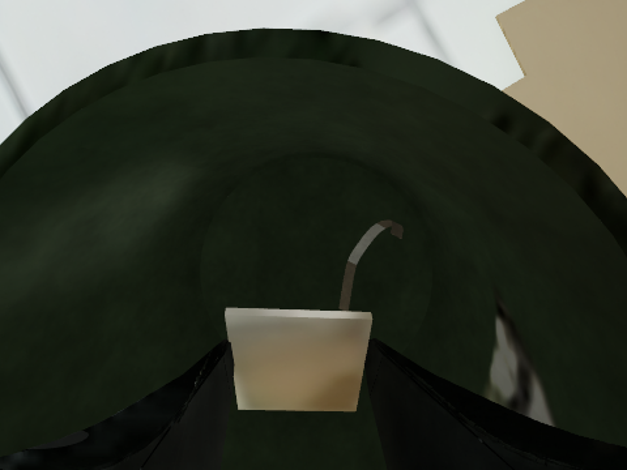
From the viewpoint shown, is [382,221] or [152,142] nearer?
[152,142]

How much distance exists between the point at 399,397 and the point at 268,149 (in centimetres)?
17.8

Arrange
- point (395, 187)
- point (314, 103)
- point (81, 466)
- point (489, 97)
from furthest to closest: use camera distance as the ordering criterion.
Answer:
1. point (395, 187)
2. point (314, 103)
3. point (489, 97)
4. point (81, 466)

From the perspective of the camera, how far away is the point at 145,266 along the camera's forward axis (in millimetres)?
227

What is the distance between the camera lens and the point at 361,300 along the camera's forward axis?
27.4 cm

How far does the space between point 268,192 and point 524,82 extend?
18.3 cm

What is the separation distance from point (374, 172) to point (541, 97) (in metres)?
0.115

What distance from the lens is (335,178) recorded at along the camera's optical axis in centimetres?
27.1

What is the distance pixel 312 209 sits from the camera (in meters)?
0.274

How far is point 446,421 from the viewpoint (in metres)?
0.074

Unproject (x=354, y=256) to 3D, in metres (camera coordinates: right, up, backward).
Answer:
(0.028, -0.015, -0.270)

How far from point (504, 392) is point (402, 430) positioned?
0.111 metres

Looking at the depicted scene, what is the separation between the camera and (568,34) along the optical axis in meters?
0.256

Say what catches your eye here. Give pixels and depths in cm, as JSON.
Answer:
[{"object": "small tan board", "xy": [314, 353], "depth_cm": 13.0}, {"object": "thin curved strip", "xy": [354, 255], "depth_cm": 27.0}]

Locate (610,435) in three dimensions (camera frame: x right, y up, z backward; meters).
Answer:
(0.093, -0.063, -0.128)

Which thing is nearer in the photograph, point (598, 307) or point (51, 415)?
point (598, 307)

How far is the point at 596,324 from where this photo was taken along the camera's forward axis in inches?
5.01

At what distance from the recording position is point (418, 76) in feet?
0.340
